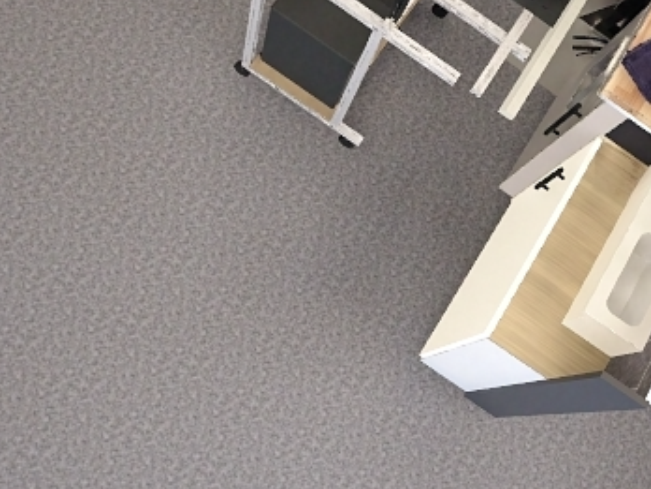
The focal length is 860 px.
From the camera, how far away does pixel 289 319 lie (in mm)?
1972

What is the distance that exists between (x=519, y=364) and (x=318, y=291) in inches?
22.73

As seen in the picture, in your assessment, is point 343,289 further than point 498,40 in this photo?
Yes

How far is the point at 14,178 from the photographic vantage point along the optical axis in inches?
76.59

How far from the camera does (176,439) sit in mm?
1884

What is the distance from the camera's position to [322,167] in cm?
205.8

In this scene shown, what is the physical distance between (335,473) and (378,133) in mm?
794

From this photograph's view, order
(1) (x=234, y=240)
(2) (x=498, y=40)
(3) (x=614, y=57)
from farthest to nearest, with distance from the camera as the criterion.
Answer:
1. (1) (x=234, y=240)
2. (3) (x=614, y=57)
3. (2) (x=498, y=40)

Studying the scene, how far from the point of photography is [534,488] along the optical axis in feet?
6.484

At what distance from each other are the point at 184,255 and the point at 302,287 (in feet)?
0.894

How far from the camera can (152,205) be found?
197.9 centimetres

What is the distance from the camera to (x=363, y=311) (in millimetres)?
2001

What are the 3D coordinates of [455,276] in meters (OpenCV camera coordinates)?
(0.311, 0.076, 2.053)

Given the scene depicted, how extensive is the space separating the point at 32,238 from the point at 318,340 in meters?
0.658

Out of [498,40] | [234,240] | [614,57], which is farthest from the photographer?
[234,240]

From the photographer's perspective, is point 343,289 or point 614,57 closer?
point 614,57

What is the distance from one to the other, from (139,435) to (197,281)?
13.51 inches

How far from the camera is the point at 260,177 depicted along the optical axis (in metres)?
2.031

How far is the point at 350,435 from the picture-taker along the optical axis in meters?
1.940

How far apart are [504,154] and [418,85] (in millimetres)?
278

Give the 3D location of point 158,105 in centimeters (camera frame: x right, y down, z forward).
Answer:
(-38.6, -32.2, 202.9)

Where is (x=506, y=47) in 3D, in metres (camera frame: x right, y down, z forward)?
(0.326, -0.355, 1.526)
